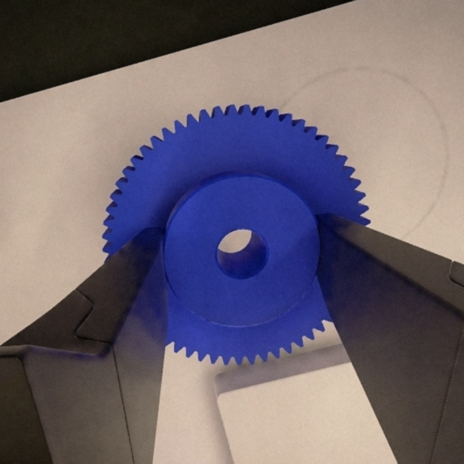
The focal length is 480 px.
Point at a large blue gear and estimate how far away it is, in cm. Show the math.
Pixel: (254, 152)
Edges: (186, 350), (278, 109)
Apparent size = sqrt((278 - 186)^2 + (350 - 109)^2) = 258 px
Actual size: about 6.0 cm
Distance = focal length * actual size / apparent size = 480 * 6.0 / 258 = 11.2 cm
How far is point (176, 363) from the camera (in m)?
0.176
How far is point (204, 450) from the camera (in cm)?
18.3
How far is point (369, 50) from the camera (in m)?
0.154
